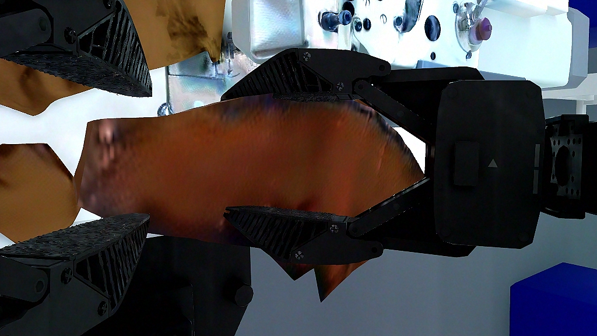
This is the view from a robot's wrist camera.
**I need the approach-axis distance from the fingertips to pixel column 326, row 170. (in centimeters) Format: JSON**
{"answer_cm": 10.8}

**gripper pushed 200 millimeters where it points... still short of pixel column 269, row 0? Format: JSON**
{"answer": false}

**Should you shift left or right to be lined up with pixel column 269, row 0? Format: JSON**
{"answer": "right"}

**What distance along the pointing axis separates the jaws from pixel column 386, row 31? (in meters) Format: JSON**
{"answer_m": 0.177}

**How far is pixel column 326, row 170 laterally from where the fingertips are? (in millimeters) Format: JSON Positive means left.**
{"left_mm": -79}

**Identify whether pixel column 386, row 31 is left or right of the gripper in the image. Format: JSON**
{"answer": "right"}

